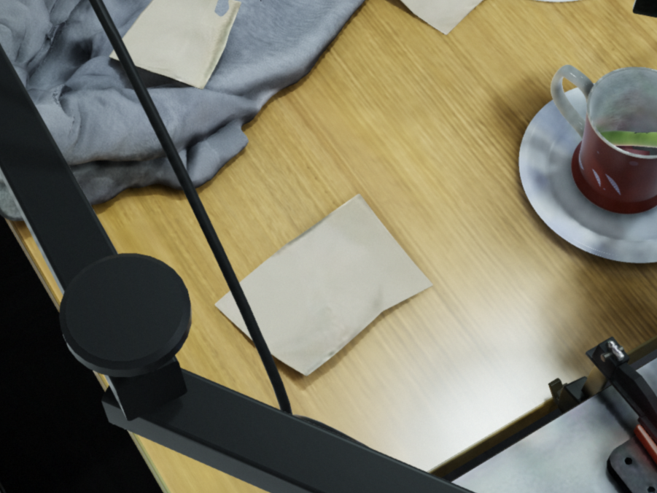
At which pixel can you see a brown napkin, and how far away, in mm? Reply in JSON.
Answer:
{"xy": [343, 279], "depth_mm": 1119}

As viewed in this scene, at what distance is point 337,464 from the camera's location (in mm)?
415

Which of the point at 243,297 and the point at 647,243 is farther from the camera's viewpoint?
the point at 647,243

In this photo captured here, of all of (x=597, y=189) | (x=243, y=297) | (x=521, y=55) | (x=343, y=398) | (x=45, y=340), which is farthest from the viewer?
(x=45, y=340)

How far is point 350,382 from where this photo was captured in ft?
3.521

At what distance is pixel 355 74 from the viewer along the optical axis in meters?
1.229

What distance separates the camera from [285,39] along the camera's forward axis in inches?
47.77

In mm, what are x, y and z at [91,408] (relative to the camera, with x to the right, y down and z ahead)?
(-341, 233, 1903)

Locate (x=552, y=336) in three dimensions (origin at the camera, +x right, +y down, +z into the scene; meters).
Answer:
(0.185, 0.074, 1.096)

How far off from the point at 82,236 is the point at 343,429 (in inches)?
25.31

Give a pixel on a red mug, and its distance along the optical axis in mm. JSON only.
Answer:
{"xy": [608, 185], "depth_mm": 1130}

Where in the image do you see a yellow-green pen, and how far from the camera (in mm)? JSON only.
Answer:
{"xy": [650, 137], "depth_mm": 1097}

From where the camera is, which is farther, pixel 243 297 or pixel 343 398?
pixel 343 398

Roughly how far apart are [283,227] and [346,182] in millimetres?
72

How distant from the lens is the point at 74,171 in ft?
3.681

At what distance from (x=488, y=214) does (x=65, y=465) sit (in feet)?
3.058

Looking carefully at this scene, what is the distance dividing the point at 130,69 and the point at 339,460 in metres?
0.143

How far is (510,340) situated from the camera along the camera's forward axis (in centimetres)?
109.4

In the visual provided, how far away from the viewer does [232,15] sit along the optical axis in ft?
3.904

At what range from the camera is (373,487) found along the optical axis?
41.1 centimetres
